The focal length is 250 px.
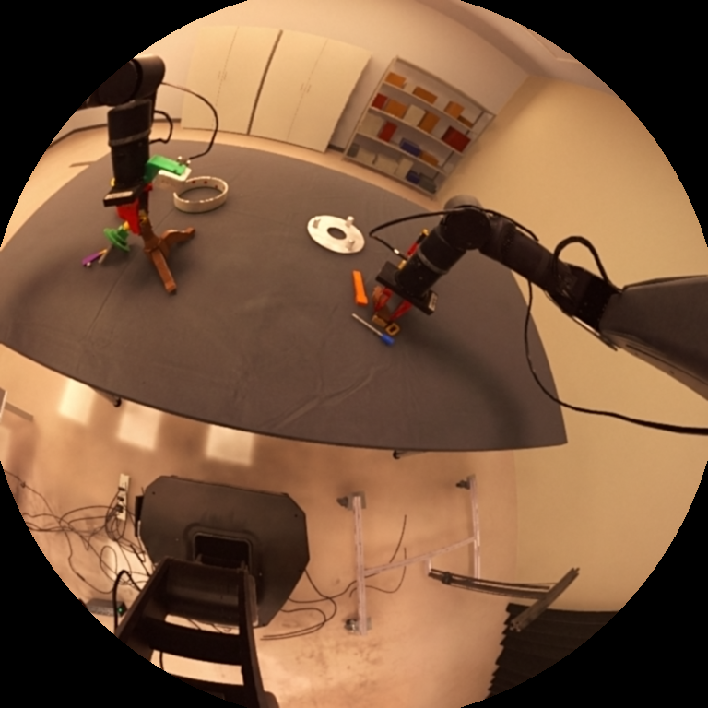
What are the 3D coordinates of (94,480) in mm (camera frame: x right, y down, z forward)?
(-1240, 606, 644)

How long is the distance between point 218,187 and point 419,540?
179.3 centimetres

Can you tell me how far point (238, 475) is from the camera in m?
1.006

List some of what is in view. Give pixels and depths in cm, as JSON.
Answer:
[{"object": "white ring band", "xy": [199, 182], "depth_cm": 44.7}, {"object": "green stepped disc", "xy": [116, 240], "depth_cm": 27.4}, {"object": "carrier disc", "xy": [314, 233], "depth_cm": 51.4}, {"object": "pedestal", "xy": [155, 243], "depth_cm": 30.4}]

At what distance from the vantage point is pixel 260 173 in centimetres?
57.7

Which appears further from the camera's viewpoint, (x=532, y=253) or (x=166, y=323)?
(x=166, y=323)

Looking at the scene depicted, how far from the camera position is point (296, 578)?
0.620 metres

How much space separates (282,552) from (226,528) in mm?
205

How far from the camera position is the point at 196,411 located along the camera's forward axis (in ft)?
0.924

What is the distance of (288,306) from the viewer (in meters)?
0.411

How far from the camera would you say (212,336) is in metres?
0.335

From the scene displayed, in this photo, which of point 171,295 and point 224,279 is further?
point 224,279

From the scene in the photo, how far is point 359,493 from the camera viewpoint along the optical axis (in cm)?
109.2

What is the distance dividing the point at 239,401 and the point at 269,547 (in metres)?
0.685

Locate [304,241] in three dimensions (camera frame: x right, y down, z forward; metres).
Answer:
(-0.105, -0.239, 0.501)

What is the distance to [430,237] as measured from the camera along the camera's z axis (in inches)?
12.46

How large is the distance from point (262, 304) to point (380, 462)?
3.874 feet

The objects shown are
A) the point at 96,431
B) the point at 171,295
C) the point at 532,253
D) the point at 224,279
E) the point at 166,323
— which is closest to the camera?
the point at 532,253
